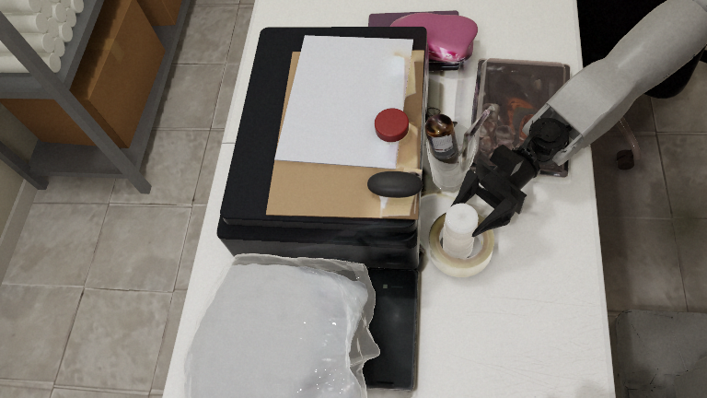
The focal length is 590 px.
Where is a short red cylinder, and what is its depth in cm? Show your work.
Position in the image: (397, 130)
Edge pixels: (374, 125), (408, 125)
Apparent size = 408 - 374 = 34 px
Physical size ≈ 5.7 cm
Depth = focal length × physical size / apparent size = 590 × 5.7 / 34 = 98.9 cm
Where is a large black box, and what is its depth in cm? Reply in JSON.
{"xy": [349, 245], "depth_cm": 99.3}
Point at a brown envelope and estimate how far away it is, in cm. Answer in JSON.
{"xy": [290, 188], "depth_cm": 99.2}
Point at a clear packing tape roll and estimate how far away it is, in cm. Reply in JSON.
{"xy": [453, 267], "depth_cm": 101.4}
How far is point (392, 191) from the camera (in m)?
0.941
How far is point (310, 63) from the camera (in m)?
1.108
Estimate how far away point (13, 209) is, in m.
2.039
